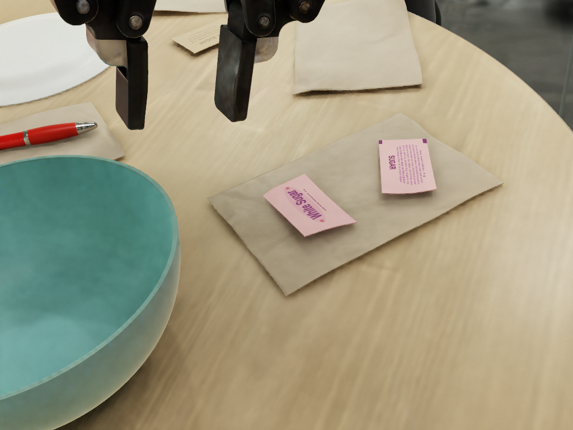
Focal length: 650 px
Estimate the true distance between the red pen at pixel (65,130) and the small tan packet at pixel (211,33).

Roughly 191 millimeters.

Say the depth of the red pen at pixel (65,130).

It's 505 millimeters away.

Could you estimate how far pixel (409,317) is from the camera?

About 353 millimeters from the camera.

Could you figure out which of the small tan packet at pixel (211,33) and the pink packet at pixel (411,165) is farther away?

The more distant is the small tan packet.

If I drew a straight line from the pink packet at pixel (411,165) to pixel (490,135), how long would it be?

Close to 73 millimeters.

